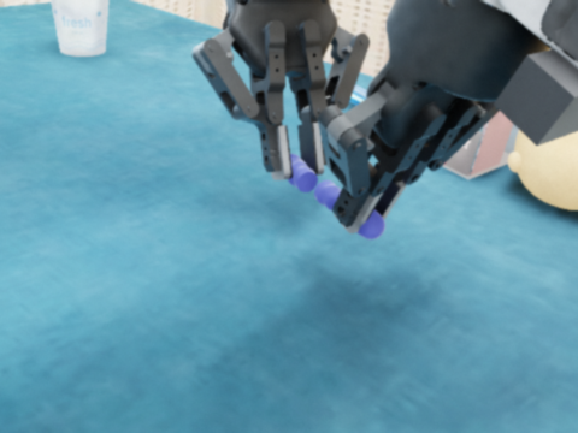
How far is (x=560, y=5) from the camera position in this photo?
26.1 centimetres

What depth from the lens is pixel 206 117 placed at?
2.323 ft

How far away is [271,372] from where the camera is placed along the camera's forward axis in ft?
1.20

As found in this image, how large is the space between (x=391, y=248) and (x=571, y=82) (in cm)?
24.4

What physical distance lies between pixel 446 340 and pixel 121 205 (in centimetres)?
26.2

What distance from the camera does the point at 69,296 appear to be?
1.358ft

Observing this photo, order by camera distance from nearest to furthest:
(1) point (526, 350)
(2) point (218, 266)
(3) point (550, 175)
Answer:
1. (1) point (526, 350)
2. (2) point (218, 266)
3. (3) point (550, 175)

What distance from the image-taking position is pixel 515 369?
383mm

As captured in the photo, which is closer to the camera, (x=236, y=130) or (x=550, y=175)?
(x=550, y=175)

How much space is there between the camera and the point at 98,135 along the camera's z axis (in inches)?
25.38

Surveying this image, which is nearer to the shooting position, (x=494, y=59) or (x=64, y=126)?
(x=494, y=59)

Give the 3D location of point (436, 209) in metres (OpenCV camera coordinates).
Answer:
(0.117, -0.005, 0.553)

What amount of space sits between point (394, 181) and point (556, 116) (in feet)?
0.51

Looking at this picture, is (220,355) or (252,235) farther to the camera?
(252,235)

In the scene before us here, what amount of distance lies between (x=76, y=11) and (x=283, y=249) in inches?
20.51

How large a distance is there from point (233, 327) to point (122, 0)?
37.59 inches

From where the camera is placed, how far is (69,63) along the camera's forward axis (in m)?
0.85

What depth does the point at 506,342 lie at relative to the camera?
404mm

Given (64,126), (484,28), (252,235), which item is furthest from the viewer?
(64,126)

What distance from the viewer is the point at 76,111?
0.70 meters

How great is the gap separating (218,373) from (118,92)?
1.571ft

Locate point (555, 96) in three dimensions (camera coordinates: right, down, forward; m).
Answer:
(0.100, -0.045, 0.262)

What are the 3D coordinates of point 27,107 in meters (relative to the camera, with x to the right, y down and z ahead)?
(-0.264, -0.110, 0.698)
